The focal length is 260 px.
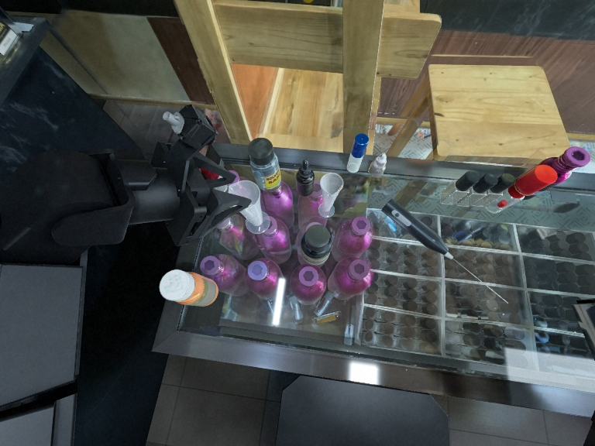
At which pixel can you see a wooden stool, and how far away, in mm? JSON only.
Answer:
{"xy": [508, 102], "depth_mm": 663}

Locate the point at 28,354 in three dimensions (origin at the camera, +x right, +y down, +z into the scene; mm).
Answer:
(-204, 100, 200)

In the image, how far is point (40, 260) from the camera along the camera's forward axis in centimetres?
22.8

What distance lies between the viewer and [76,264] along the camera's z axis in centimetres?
25.4

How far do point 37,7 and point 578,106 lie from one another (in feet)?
9.102

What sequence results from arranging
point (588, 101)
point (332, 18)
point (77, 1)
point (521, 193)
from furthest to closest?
1. point (588, 101)
2. point (77, 1)
3. point (521, 193)
4. point (332, 18)

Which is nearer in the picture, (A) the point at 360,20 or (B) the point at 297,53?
(A) the point at 360,20

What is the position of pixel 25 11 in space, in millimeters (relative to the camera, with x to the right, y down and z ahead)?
(-1331, -1036, 1290)

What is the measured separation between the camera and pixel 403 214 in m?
0.480

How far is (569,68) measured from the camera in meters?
1.223

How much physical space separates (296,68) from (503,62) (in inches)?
51.34

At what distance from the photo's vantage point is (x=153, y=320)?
43.35 inches

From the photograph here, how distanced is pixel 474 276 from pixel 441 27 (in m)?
1.181

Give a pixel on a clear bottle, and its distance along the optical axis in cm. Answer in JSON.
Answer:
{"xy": [509, 199], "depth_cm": 45.5}

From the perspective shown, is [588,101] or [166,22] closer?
[166,22]

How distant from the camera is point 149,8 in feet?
3.953

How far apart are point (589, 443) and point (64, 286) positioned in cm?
48.2

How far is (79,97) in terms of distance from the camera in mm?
666

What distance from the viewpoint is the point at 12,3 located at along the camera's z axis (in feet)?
4.139
